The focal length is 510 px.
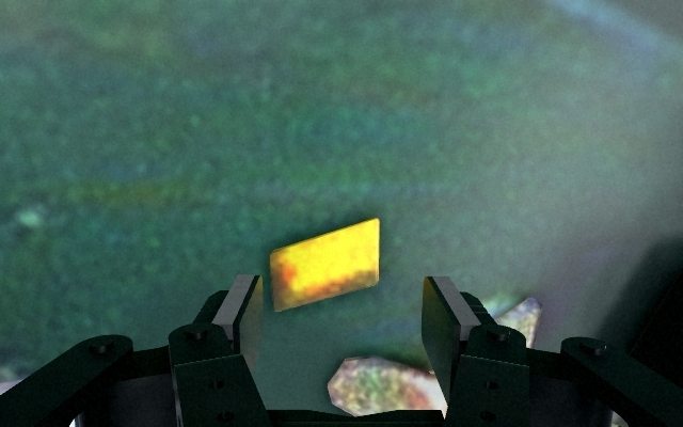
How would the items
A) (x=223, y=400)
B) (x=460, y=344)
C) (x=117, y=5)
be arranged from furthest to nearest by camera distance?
(x=117, y=5) → (x=460, y=344) → (x=223, y=400)

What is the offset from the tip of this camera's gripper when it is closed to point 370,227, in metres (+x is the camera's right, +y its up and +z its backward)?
(0.012, 0.023, -0.068)

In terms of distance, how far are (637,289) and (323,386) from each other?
0.497ft

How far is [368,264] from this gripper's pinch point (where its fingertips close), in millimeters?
72

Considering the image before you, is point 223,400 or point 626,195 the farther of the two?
point 626,195

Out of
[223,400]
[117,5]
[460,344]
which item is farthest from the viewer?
[117,5]

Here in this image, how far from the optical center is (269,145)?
0.737 feet

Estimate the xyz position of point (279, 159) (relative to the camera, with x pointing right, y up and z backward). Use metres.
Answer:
(-0.027, 0.024, -0.226)

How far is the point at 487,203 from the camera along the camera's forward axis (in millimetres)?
230

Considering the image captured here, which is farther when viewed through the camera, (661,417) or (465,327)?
(465,327)

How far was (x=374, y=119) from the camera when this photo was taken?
22.4cm

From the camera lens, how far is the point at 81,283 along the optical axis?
9.10 inches

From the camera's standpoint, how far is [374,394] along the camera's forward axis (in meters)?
0.231

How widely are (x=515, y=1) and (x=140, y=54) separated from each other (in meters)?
0.161

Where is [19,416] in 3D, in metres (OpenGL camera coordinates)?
(-0.052, -0.033, -0.083)

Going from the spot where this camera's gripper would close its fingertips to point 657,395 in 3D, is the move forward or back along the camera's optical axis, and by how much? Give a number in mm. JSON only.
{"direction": "back", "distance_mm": 63}

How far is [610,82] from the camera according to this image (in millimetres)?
224

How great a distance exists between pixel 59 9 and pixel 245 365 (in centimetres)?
19.6

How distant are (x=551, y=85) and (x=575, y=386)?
15.5 centimetres

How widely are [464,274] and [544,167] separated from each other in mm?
60

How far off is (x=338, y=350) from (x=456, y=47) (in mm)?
145

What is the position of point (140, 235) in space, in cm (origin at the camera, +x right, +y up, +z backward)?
(-8.9, -1.0, -22.9)

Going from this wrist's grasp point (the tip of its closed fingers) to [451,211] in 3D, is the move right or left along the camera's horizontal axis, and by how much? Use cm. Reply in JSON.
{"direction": "right", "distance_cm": 4.9}

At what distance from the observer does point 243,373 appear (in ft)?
0.288

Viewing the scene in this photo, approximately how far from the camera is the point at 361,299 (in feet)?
0.770

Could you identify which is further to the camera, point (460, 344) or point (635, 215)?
point (635, 215)

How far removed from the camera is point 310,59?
8.67 inches
